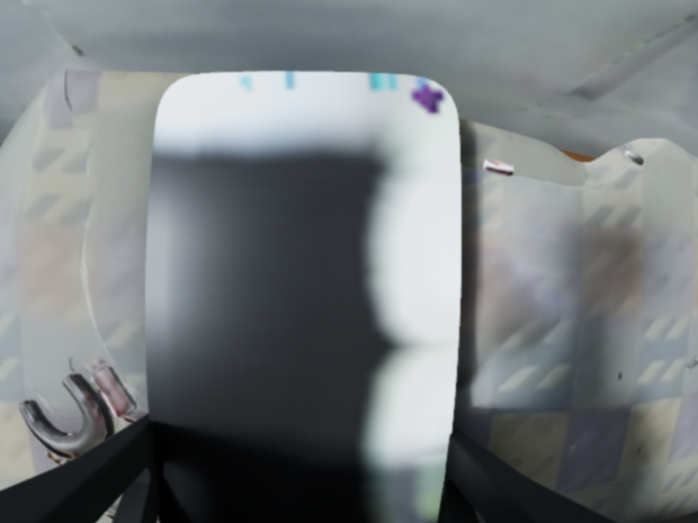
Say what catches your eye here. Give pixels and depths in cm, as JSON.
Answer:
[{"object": "phone", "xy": [312, 358], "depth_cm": 9.1}]

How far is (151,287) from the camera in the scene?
89mm

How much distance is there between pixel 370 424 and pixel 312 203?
0.05 metres

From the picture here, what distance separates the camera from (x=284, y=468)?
9.0 centimetres

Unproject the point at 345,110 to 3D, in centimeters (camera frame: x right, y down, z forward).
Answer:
(-0.1, -3.3, 9.2)

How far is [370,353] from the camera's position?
0.301 ft

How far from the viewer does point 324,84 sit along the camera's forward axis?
0.300ft

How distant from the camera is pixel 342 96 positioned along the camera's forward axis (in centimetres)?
9.2

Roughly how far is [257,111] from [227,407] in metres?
0.07

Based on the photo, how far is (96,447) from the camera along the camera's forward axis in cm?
7.0

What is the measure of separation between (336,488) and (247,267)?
2.16 inches

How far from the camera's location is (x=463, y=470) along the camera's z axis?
0.08m

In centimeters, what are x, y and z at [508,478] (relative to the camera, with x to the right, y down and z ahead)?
(3.0, 3.9, 6.9)

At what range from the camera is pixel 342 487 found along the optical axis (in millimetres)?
91
